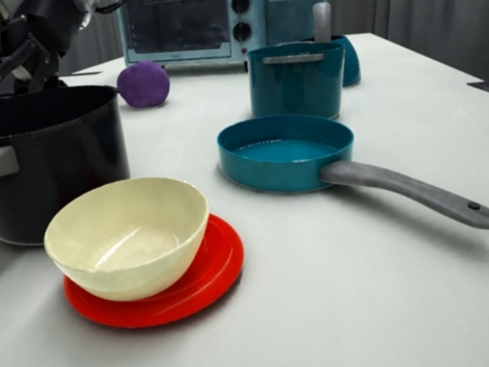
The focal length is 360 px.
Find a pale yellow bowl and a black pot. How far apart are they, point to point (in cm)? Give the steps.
Pale yellow bowl: pixel (133, 261), depth ≈ 19.9 cm
Black pot: pixel (49, 159), depth ≈ 21.2 cm
Gap in the image plane ≈ 7.5 cm
Depth gap = 21.2 − 19.9 = 1.3 cm
Total distance = √(gap in the image plane² + depth gap²) = √(7.5² + 1.3²) = 7.6 cm
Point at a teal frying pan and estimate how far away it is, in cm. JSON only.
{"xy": [326, 154], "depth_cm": 32.4}
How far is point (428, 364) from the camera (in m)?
0.137
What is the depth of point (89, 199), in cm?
20.9
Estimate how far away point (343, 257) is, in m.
0.198
